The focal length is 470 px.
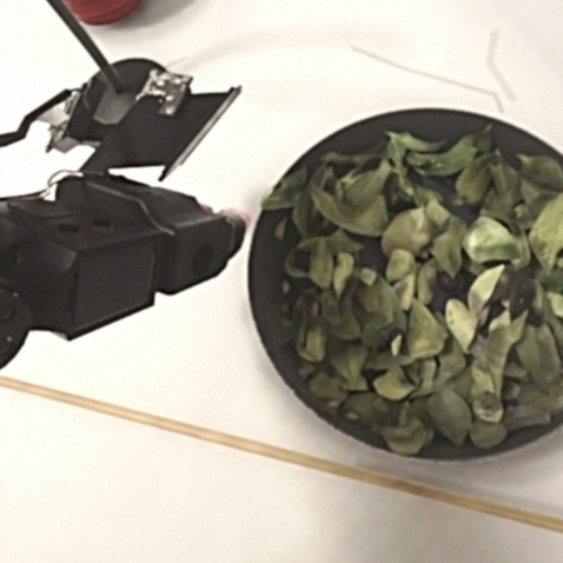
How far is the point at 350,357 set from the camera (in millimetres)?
279

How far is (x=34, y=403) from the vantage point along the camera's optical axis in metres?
0.32

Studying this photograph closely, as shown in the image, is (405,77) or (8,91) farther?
(8,91)

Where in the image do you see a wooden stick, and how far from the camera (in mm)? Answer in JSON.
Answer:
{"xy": [441, 497], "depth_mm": 253}

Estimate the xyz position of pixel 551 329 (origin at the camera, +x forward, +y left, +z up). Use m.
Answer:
(0.271, -0.161, -0.028)

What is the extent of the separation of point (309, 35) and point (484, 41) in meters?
0.14

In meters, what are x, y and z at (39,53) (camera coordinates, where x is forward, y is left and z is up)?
(0.432, 0.221, 0.211)

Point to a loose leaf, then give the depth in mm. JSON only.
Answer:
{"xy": [446, 242], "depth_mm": 285}

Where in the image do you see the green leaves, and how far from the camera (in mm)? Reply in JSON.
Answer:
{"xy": [558, 332], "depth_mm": 269}

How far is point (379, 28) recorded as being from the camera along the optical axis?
372 millimetres

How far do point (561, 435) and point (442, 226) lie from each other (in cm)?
13.6

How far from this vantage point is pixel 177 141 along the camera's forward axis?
0.20 meters

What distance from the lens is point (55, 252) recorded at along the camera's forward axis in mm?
141

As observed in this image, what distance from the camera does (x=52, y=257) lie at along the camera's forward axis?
141 millimetres

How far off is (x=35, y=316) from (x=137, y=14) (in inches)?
15.38

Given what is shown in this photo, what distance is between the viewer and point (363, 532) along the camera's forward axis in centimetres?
26.3

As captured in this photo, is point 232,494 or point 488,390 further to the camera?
point 232,494

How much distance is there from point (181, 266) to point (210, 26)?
0.31 meters

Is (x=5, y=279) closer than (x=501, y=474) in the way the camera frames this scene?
Yes

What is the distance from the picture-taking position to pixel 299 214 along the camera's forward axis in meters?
0.30
